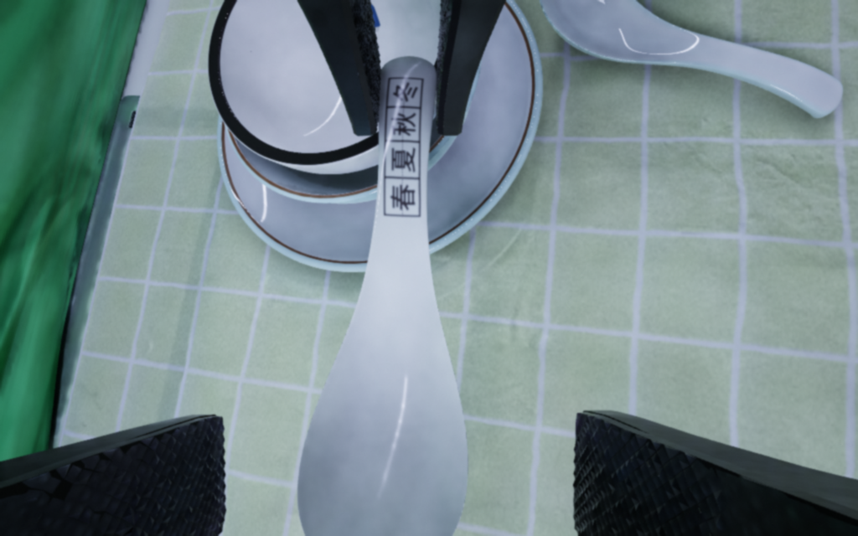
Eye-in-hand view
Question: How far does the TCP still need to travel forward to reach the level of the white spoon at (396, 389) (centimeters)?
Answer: 3.5cm

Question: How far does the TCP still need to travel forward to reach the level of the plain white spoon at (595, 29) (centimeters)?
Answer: 13.8cm

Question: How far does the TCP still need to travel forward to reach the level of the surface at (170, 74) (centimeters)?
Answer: 20.5cm

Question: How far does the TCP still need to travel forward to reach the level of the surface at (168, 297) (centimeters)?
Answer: 17.1cm

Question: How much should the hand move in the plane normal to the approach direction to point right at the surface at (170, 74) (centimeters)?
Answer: left by 16.9cm; up by 16.2cm

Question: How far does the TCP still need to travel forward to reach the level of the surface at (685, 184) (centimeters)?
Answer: 11.4cm

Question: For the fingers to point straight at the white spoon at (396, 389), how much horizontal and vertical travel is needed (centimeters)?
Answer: left by 0.3cm; up by 0.2cm

